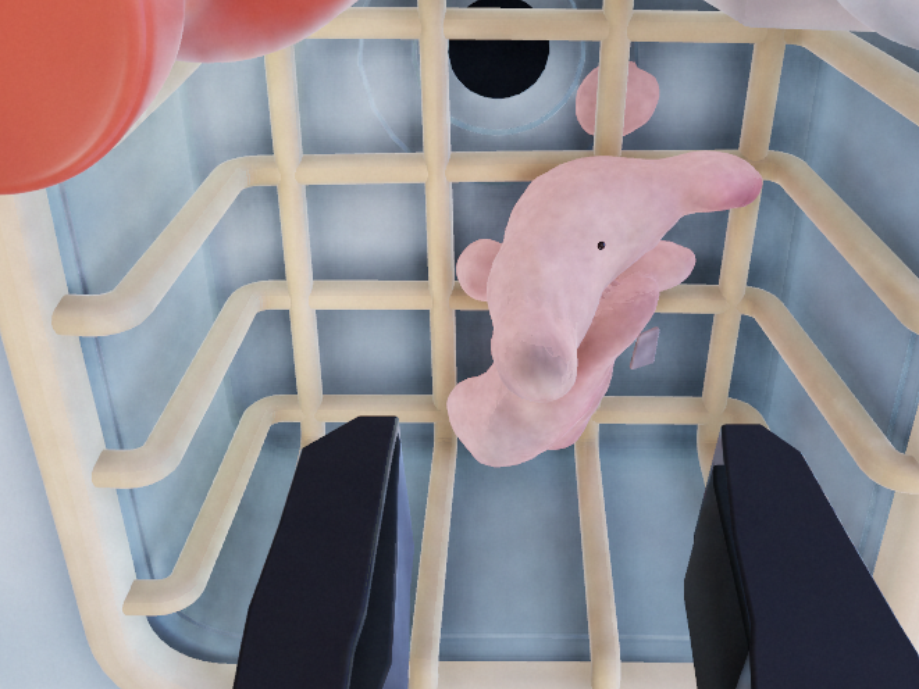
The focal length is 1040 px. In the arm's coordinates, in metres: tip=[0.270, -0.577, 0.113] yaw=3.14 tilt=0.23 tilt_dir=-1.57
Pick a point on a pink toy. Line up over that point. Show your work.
Pink toy: pixel (555, 342)
Spot straight below the gripper: (540, 379)
Gap right in the image ≈ 0.002 m
Gap up in the image ≈ 0.004 m
Image right, in the arm's axes = (cos(yaw), sin(yaw)) = (cos(3.14), sin(3.14)) = (-1.000, 0.002)
Image up, in the arm's axes = (-sin(yaw), cos(yaw)) = (-0.002, -1.000)
Move = gap right × image right + gap up × image up = 0.002 × (-1.000, 0.002) + 0.004 × (-0.002, -1.000) = (-0.002, -0.004) m
New position = tip + move = (0.270, -0.577) + (-0.002, -0.004) = (0.268, -0.581) m
Length of the move = √((-0.002)² + (-0.004)²) = 0.004 m
Lined up before moving (within 0.02 m)? 0.004 < 0.02, so yes
